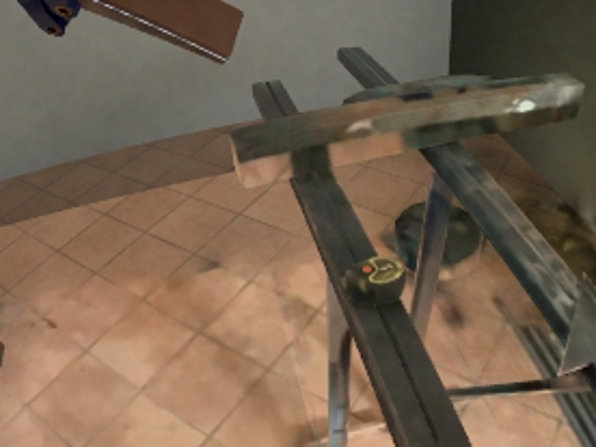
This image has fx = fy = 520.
The tape measure: how wide in centimetres? Use a full sentence. The physical width of the tape measure comes out to 7.2 centimetres.
What's nearer the camera in this picture, the tape measure or the rectangular beam? Use a full sentence. Between the tape measure and the rectangular beam, the one that comes first in depth is the tape measure.
Give me the depth of the grey steel rail near (473, 180). Answer in centimetres. Use a full sentence. The grey steel rail near (473, 180) sits 78.8 centimetres from the camera.
